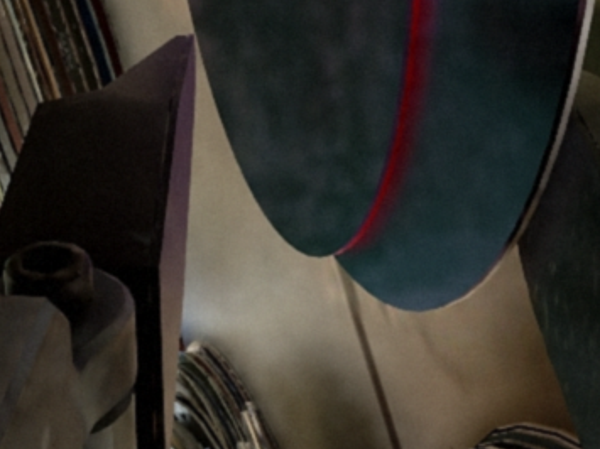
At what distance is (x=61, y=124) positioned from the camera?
0.10m

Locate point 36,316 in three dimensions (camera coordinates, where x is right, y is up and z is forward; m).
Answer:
(-0.013, -0.005, 0.058)

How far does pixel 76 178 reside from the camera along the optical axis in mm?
88

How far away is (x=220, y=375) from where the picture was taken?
389 millimetres

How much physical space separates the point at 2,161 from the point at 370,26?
250 millimetres

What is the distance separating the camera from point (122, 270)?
0.256 feet

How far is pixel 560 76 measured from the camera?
94 millimetres

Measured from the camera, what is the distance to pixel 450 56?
0.11 m

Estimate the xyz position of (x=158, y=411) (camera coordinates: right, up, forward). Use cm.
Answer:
(-1.0, -1.3, 8.4)

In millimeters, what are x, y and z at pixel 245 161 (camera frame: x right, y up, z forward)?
(-9, 10, 198)

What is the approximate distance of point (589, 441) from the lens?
0.09 m

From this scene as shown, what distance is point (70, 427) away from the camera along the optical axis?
6.5 cm

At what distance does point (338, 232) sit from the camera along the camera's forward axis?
0.505 feet
